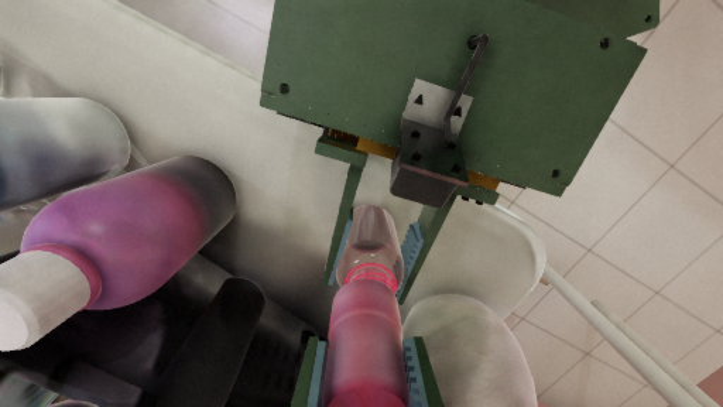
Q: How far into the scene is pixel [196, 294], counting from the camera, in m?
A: 0.212
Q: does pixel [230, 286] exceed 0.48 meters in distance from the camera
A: no
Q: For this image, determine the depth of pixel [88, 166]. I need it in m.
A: 0.179
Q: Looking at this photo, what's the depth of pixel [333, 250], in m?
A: 0.167
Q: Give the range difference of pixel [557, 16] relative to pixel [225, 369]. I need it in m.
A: -0.057
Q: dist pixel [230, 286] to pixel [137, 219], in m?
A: 0.114
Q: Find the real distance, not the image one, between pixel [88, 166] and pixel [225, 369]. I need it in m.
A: 0.151
